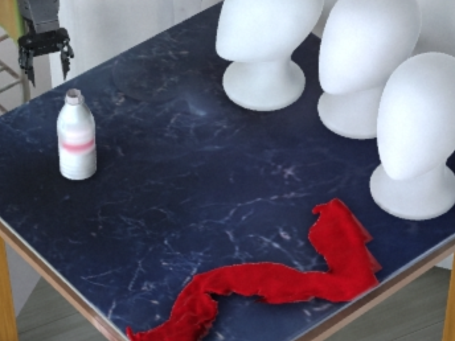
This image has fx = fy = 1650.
The real width of the white plastic bottle is roughly 0.07 meters.
The distance of the white plastic bottle near x=80, y=138 from the bright red scarf near x=192, y=302 is about 0.40 meters.
